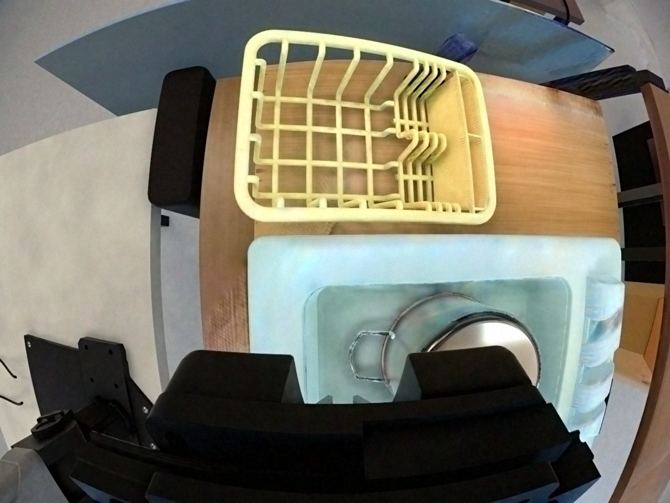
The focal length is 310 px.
camera depth of the yellow dish rack located at (473, 167) (cm)	21.8
the spot at pixel (469, 78) depth value (cm)	21.0
depth at the spot at pixel (582, 397) (cm)	15.2
range to the spot at pixel (247, 79) (cm)	16.7
the spot at pixel (114, 405) depth (cm)	25.7
